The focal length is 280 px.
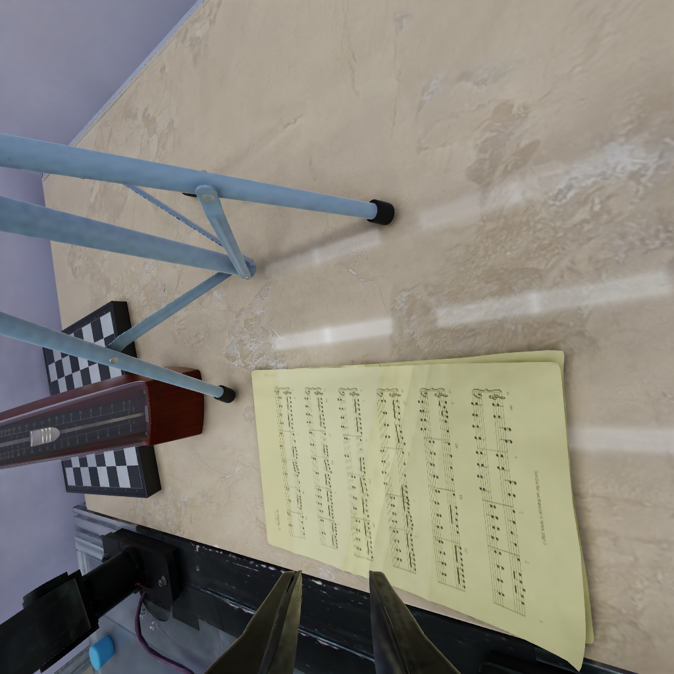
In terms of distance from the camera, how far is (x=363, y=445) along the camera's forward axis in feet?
0.899

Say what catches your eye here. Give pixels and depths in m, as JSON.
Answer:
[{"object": "brown wooden metronome", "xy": [180, 412], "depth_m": 0.367}, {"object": "yellow sheet music page", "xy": [488, 495], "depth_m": 0.222}, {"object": "light blue music stand", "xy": [88, 166], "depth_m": 0.131}, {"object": "small blue block", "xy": [100, 659], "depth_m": 0.532}]

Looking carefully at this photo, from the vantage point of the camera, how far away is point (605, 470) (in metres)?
0.196

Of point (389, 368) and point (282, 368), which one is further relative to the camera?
point (282, 368)

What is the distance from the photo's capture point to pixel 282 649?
0.073 m

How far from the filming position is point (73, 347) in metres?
0.197

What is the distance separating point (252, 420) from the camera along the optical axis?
0.352 m

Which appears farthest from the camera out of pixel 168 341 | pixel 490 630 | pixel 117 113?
pixel 117 113

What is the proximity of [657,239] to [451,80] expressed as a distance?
187 millimetres

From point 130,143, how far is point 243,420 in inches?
18.31

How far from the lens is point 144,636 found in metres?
0.500

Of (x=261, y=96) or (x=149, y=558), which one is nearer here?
(x=261, y=96)

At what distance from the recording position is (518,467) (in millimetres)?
210

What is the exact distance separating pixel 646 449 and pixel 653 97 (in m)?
0.222

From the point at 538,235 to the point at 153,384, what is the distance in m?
0.417

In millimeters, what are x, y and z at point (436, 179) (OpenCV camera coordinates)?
(83, -132, 237)

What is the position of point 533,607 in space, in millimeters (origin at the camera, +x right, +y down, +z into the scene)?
(145, 200, 209)

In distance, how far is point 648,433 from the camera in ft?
0.606
